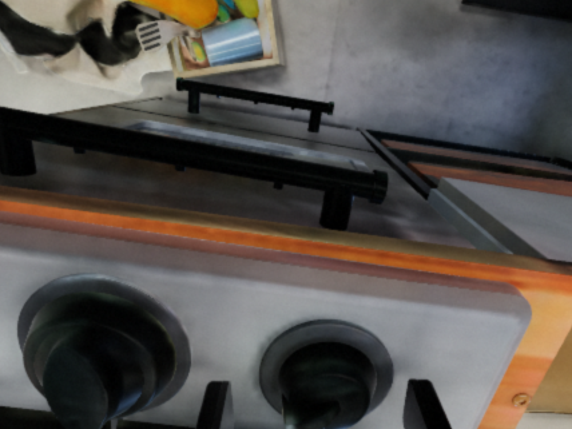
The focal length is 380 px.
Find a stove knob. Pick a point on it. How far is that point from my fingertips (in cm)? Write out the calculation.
Where the fingertips would meet: at (318, 387), depth ~ 13.6 cm
Stove knob: at (330, 378), depth ~ 12.3 cm
Forward = object depth - fingertip depth = 12.3 - 13.6 = -1.3 cm
Right of the fingertips ~ 0.3 cm
Down from the fingertips ~ -0.7 cm
Distance = sqrt(forward**2 + right**2 + down**2) = sqrt((-1.3)**2 + 0.3**2 + (-0.7)**2) = 1.5 cm
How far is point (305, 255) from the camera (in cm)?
13.2
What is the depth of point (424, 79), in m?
0.620
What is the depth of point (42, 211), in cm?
12.7
